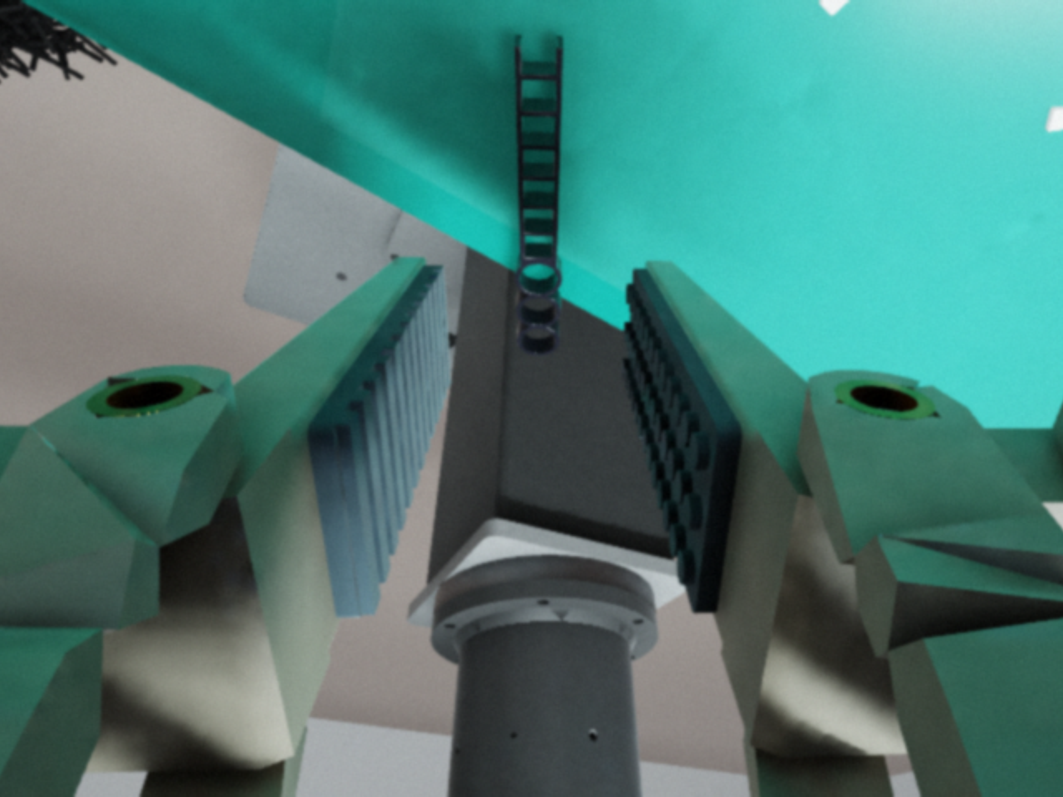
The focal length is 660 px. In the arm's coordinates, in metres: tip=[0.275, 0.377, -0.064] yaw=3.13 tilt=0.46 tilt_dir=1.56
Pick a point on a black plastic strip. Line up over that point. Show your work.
Black plastic strip: pixel (532, 138)
Spot straight below the gripper: (537, 206)
Offset right in the image ≈ -0.001 m
Offset up in the image ≈ 0.012 m
Image right, in the arm's axes = (cos(yaw), sin(yaw)) = (cos(3.13), sin(3.13)) = (-1.000, 0.012)
Image up, in the arm's axes = (-sin(yaw), cos(yaw)) = (-0.012, -1.000)
Move = offset right × image right + offset up × image up = -0.001 × (-1.000, 0.012) + 0.012 × (-0.012, -1.000) = (0.001, -0.012) m
Goal = tip + move = (0.275, 0.377) + (0.001, -0.012) = (0.276, 0.365) m
Distance to move = √(0.001² + (-0.012)²) = 0.012 m
Lined up before the move (within 0.02 m)? 0.012 < 0.02, so yes
